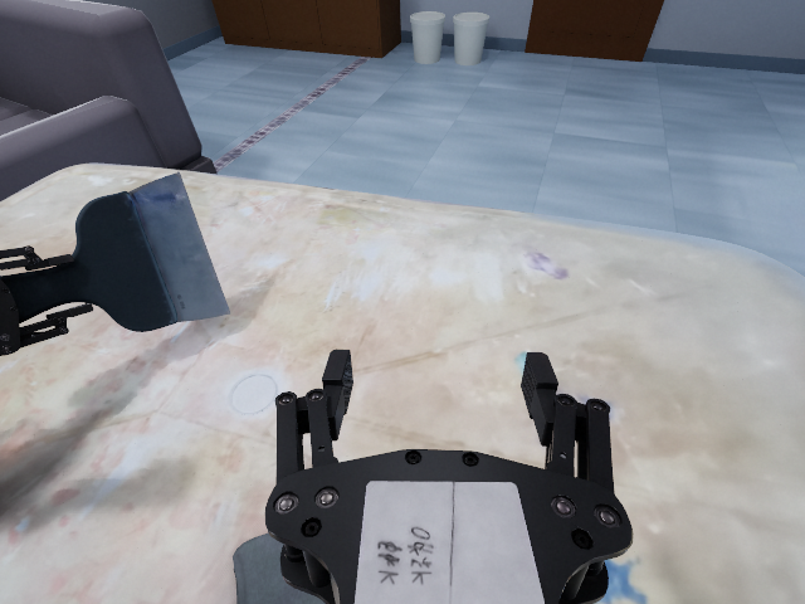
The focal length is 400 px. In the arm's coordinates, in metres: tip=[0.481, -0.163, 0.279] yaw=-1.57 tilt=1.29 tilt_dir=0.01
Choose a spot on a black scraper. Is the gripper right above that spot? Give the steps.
Black scraper: at (117, 238)
Going straight down, the gripper lands at: (427, 529)
Gap right in the image ~ -0.322 m
Gap up in the image ~ 0.222 m
Image right, in the arm's axes = (cos(yaw), sin(yaw)) = (cos(-1.57), sin(-1.57)) = (0.001, -1.000)
Image up, in the arm's axes = (-sin(yaw), cos(yaw)) = (1.000, 0.001)
Move = gap right * image right + gap up * image up = -0.322 * (0.001, -1.000) + 0.222 * (1.000, 0.001) = (0.222, 0.322) m
Target = tip + move = (0.481, -0.163) + (0.222, 0.322) = (0.703, 0.159) m
Distance to move = sqrt(0.222**2 + 0.322**2) = 0.391 m
Lined up (within 0.02 m)? 0.391 >= 0.02, so no
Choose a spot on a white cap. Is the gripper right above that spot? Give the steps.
White cap: at (254, 395)
Going straight down, the gripper lands at: (427, 529)
Gap right in the image ~ -0.189 m
Gap up in the image ~ 0.122 m
Image right, in the arm's axes = (cos(yaw), sin(yaw)) = (cos(-1.57), sin(-1.57)) = (0.001, -1.000)
Image up, in the arm's axes = (-sin(yaw), cos(yaw)) = (1.000, 0.001)
Move = gap right * image right + gap up * image up = -0.189 * (0.001, -1.000) + 0.122 * (1.000, 0.001) = (0.122, 0.189) m
Target = tip + move = (0.481, -0.163) + (0.122, 0.189) = (0.603, 0.026) m
Distance to move = sqrt(0.122**2 + 0.189**2) = 0.225 m
Lined up (within 0.02 m)? 0.225 >= 0.02, so no
